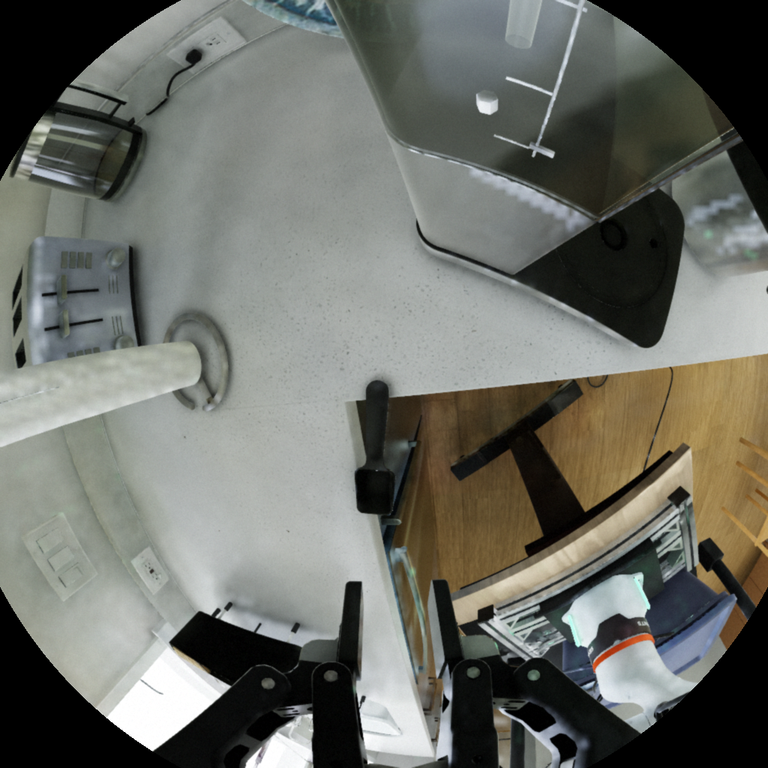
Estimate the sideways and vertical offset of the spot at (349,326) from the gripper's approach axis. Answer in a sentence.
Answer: Shift 1.6 inches left and 3.5 inches up.
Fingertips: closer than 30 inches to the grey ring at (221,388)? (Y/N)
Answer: Y
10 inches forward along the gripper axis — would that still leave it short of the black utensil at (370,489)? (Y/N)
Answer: N
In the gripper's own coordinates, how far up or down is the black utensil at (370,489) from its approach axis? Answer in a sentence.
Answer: Move 3.7 inches down.
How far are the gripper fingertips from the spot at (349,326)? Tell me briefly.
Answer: About 9.9 inches from the spot at (349,326).
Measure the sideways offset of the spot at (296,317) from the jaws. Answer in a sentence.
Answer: That's 4.0 inches left.
